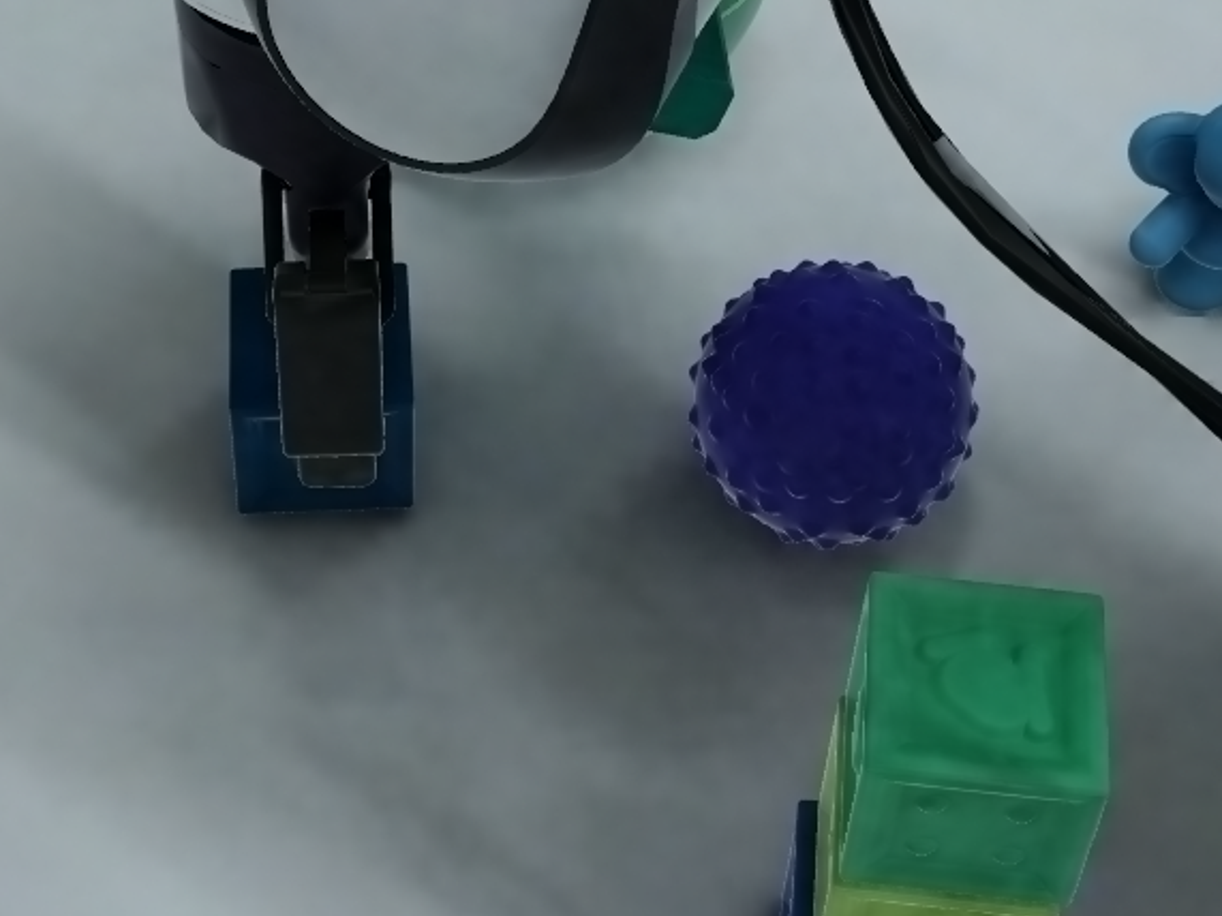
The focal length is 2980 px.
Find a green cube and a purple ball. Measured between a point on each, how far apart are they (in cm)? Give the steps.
Green cube: pixel (942, 662), depth ~ 68.5 cm
Purple ball: pixel (848, 422), depth ~ 83.7 cm
Difference in the image plane ~ 4.5 cm
Depth difference = 83.7 - 68.5 = 15.2 cm
Distance = sqrt(difference in the image plane**2 + depth difference**2) = sqrt(4.5**2 + 15.2**2) = 15.9 cm
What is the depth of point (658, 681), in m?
0.868
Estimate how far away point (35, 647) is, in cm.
87.7
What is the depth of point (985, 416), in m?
0.930
